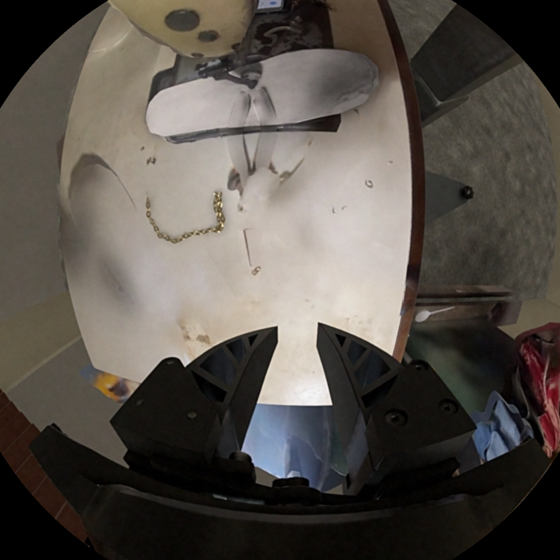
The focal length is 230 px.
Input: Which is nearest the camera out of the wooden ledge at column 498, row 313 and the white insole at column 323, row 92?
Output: the white insole
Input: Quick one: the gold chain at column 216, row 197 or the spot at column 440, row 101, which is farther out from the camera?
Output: the spot at column 440, row 101
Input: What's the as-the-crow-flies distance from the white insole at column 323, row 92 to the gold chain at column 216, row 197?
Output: about 15.1 cm
